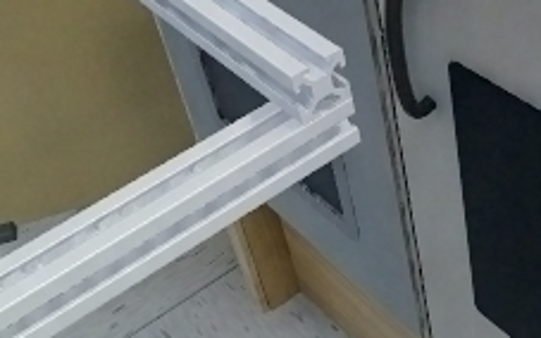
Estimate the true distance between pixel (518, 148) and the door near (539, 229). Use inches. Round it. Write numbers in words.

Two inches

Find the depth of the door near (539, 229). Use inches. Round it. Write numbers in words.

Twenty inches

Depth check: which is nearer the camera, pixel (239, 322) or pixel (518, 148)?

Pixel (518, 148)

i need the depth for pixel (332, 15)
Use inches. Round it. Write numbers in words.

Twenty-three inches

